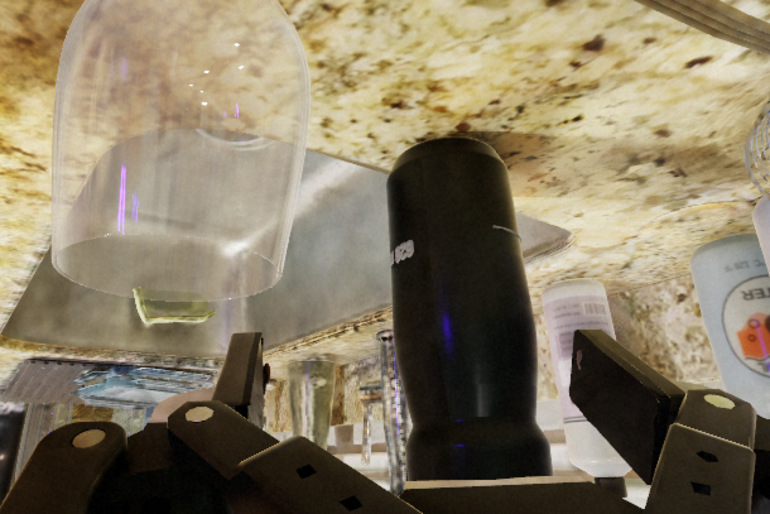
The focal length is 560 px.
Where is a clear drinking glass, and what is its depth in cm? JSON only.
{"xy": [136, 144], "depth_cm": 14.6}
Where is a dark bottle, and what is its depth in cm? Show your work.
Location: (458, 279)
Edges: (392, 318), (531, 302)
Size in pixels = sqrt((531 - 392)^2 + (318 - 302)^2) = 140 px
Actual size ≈ 6.8 cm
Distance = focal length * actual size / size in pixels = 560 * 6.8 / 140 = 27.2 cm
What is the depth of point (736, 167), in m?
0.35
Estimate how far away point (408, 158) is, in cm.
30.4
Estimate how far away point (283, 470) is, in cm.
8.0
